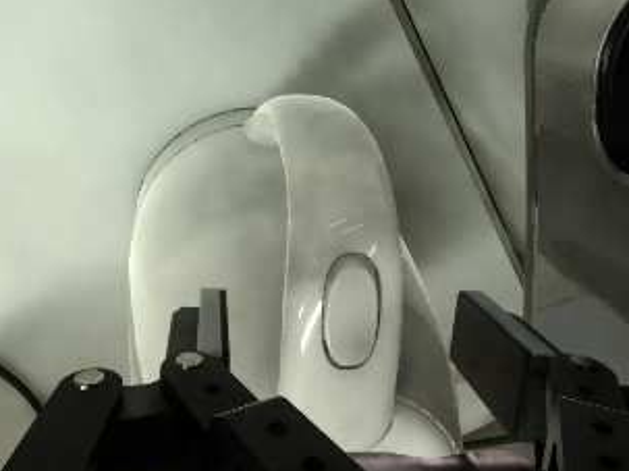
So how far is the surface at (515, 301) from the surface at (457, 241)? Tell me briefly.
Straight-line distance, the surface at (515, 301) to the surface at (457, 241): 3.1 inches.
So how far is the surface at (555, 32) from the surface at (129, 208)? Tell me briefly.
Straight-line distance, the surface at (555, 32) to the surface at (129, 208): 10.7 inches.
So how far is the surface at (245, 297) from the surface at (544, 5)? Tell me briefly.
Straight-line distance, the surface at (245, 297) to the surface at (544, 5): 6.2 inches.
